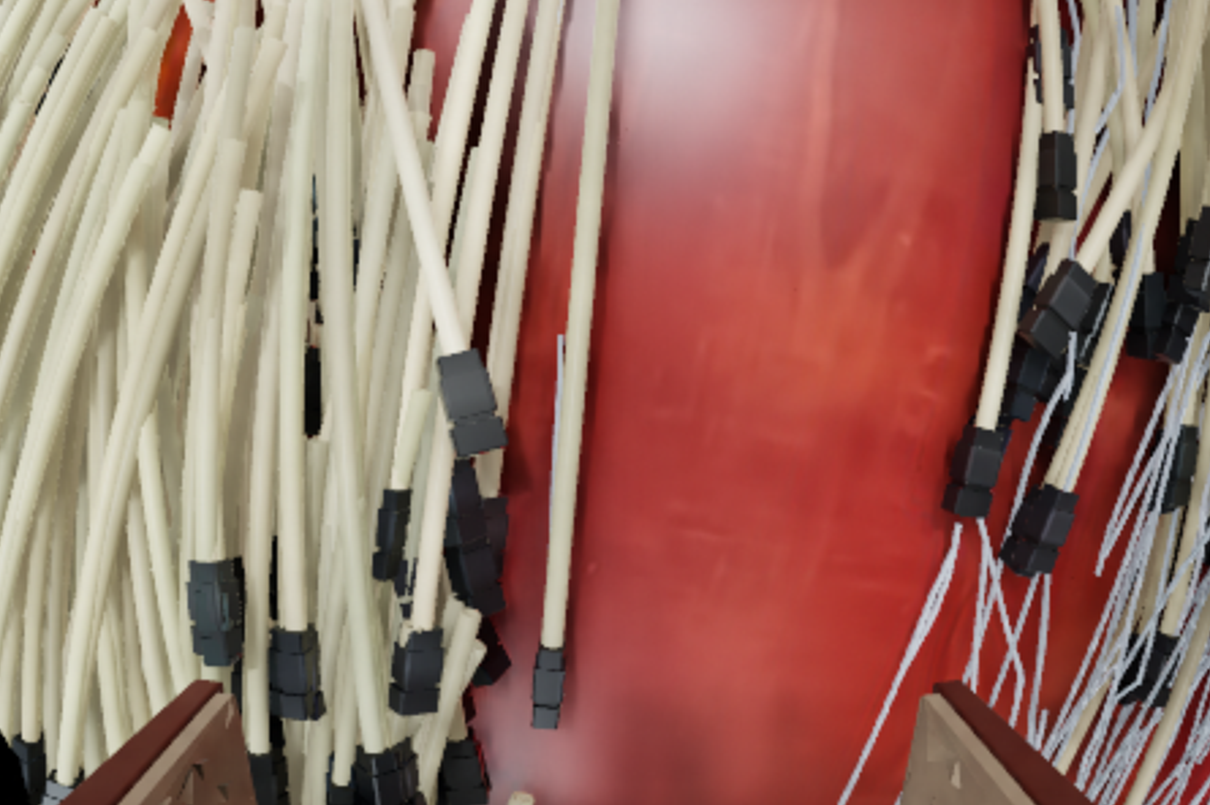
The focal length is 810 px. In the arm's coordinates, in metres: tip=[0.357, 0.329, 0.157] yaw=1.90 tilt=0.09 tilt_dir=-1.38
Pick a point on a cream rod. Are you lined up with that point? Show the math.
Cream rod: pixel (585, 213)
Spot straight below the gripper: (620, 525)
Error right in the picture ≈ -0.008 m
Error up in the picture ≈ 0.073 m
Picture right, in the arm's axes = (cos(yaw), sin(yaw)) = (cos(1.90), sin(1.90)) = (-0.323, 0.946)
Picture up, in the arm's axes = (-sin(yaw), cos(yaw)) = (-0.946, -0.323)
Move = error right × picture right + error up × picture up = -0.008 × (-0.323, 0.946) + 0.073 × (-0.946, -0.323) = (-0.066, -0.031) m
Target = tip + move = (0.357, 0.329) + (-0.066, -0.031) = (0.291, 0.298) m
Distance to move = √((-0.066)² + (-0.031)²) = 0.073 m
Lined up (within 0.02 m)? 0.073 ≥ 0.02, so no
